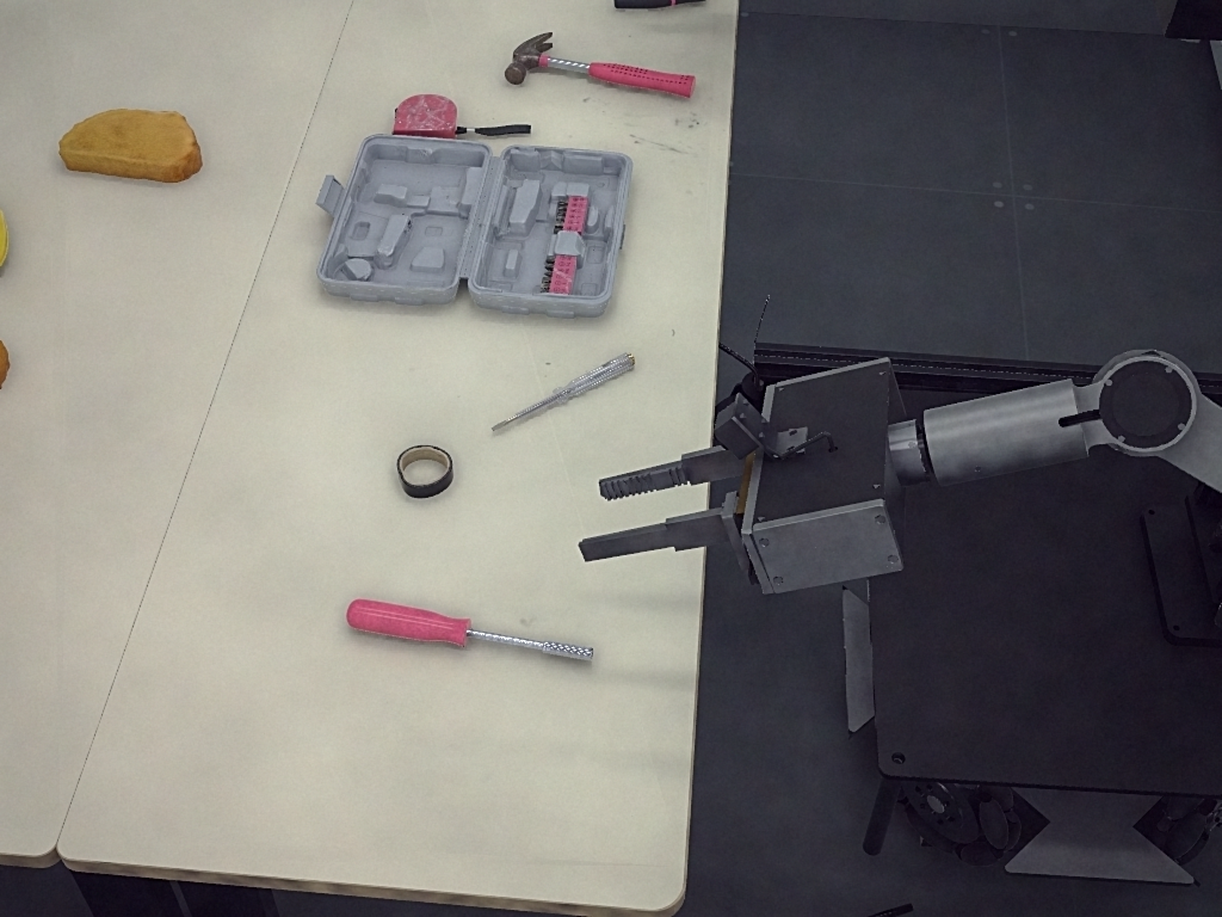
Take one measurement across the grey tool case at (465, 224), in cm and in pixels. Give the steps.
True size ≈ 25.8 cm
Opposite edges: (328, 213), (624, 238)
Size in pixels = √((624 − 328)² + (238 − 213)²) = 297 px
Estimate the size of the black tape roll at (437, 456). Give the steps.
True size ≈ 4.0 cm
Opposite edges: (398, 475), (452, 466)
Size in pixels = √((452 − 398)² + (475 − 466)²) = 55 px
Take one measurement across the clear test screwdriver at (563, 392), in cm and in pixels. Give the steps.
True size ≈ 13.2 cm
Opposite edges: (491, 429), (633, 357)
Size in pixels = √((633 − 491)² + (429 − 357)²) = 159 px
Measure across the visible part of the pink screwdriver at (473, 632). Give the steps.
True size ≈ 17.3 cm
Opposite edges: (346, 611), (592, 653)
Size in pixels = √((592 − 346)² + (653 − 611)²) = 250 px
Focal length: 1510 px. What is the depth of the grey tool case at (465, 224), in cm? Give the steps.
Depth = focal length × true size / size in pixels = 1510 × 25.8 / 297 = 131.2 cm
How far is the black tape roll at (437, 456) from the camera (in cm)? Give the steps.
Depth = focal length × true size / size in pixels = 1510 × 4.0 / 55 = 109.8 cm
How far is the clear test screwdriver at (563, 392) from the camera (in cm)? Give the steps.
Depth = focal length × true size / size in pixels = 1510 × 13.2 / 159 = 125.4 cm
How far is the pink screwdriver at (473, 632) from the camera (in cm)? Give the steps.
Depth = focal length × true size / size in pixels = 1510 × 17.3 / 250 = 104.5 cm
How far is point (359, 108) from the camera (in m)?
1.443
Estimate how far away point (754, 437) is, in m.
0.843
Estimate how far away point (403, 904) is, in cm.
168.4
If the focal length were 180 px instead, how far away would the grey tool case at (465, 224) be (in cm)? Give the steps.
Depth = focal length × true size / size in pixels = 180 × 25.8 / 297 = 15.6 cm
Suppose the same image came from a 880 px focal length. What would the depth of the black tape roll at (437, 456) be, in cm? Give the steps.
Depth = focal length × true size / size in pixels = 880 × 4.0 / 55 = 64.0 cm
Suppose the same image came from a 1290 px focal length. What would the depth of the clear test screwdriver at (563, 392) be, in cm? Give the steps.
Depth = focal length × true size / size in pixels = 1290 × 13.2 / 159 = 107.1 cm
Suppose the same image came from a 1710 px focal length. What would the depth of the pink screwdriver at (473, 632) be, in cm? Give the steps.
Depth = focal length × true size / size in pixels = 1710 × 17.3 / 250 = 118.3 cm
